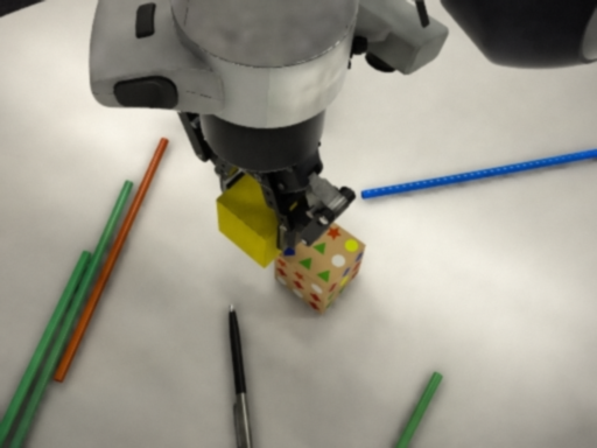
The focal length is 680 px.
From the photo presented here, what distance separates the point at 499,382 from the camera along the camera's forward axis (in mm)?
559

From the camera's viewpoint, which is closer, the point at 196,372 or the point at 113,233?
the point at 196,372

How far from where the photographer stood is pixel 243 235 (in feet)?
1.64

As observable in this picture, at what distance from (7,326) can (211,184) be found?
0.22 m

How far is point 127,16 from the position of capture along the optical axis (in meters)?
0.34

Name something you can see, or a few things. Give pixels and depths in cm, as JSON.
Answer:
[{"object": "green stick", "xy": [47, 336], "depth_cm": 55.6}, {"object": "blue stick", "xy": [393, 189], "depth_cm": 63.6}, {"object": "orange stick", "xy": [133, 214], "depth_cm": 61.5}]

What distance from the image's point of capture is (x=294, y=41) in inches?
11.57

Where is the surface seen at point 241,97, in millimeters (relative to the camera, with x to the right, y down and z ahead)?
(-27, -60, 320)

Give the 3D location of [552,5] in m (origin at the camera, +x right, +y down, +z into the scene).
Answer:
(0.091, -0.078, 0.242)

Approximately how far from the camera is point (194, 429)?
0.53 m

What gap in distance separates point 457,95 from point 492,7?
0.47 metres

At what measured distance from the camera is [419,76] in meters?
0.71

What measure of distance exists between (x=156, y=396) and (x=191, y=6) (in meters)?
0.35

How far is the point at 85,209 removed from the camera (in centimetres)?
62.4

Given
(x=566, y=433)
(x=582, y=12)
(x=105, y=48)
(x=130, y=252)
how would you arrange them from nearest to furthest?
(x=582, y=12) < (x=105, y=48) < (x=566, y=433) < (x=130, y=252)

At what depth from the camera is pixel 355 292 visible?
1.947 feet

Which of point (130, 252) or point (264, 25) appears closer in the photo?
point (264, 25)

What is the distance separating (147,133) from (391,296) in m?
0.29
